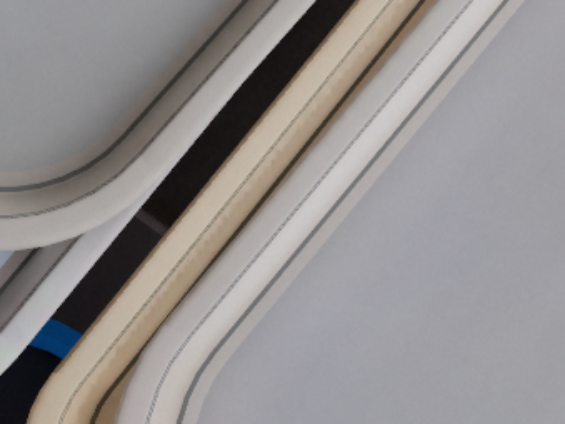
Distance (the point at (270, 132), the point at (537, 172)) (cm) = 9.3
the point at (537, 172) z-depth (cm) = 38.4
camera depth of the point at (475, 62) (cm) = 38.8
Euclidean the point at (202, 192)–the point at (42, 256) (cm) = 5.3
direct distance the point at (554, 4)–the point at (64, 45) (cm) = 16.3
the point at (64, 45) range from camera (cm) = 36.1
